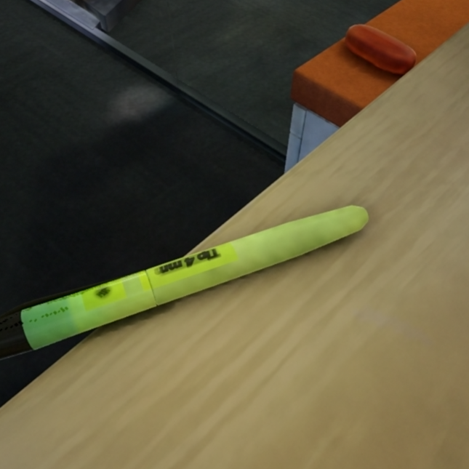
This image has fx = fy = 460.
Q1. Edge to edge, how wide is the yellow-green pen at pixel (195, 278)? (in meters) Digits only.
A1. 0.012

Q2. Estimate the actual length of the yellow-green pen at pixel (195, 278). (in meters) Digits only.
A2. 0.082

